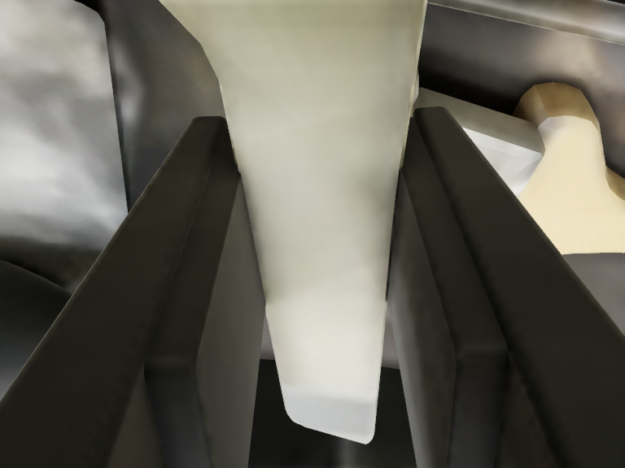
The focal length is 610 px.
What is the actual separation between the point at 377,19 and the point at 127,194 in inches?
5.27

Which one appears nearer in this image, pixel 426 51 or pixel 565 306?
pixel 565 306

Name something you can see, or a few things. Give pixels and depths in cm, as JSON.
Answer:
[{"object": "off-white tapered bar", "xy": [341, 177], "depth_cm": 5.7}]

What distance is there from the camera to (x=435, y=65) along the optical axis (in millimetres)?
130

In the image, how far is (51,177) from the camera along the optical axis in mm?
153

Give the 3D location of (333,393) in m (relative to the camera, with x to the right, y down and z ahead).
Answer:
(0.003, 0.025, 0.096)

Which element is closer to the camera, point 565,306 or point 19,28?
point 565,306

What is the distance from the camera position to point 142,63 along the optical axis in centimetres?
13.3

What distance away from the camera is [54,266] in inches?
7.21

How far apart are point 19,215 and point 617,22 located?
0.150 meters

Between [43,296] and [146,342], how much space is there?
0.450ft

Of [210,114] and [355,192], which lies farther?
[210,114]

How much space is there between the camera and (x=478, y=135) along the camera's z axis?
12.2 cm

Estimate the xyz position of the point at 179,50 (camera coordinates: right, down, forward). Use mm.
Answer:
(-29, -39, 130)

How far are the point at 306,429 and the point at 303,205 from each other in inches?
6.89

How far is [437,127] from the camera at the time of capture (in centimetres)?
6.4

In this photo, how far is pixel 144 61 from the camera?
0.435 feet

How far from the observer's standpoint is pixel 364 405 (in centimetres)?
9.9
